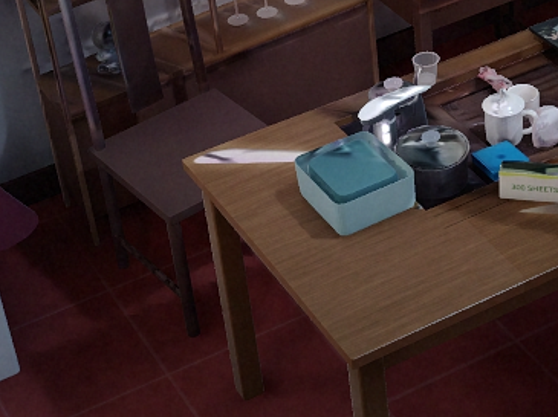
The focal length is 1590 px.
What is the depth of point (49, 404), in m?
3.991
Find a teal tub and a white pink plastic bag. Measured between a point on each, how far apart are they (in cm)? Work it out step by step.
Teal tub: at (360, 214), depth ≈ 331.3 cm
White pink plastic bag: at (545, 129), depth ≈ 356.5 cm
Difference across the image ≈ 44.7 cm
Depth difference = 356.5 - 331.3 = 25.2 cm
Total distance = √(difference across the image² + depth difference²) = √(44.7² + 25.2²) = 51.3 cm
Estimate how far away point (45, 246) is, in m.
4.517
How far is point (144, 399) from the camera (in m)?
3.979
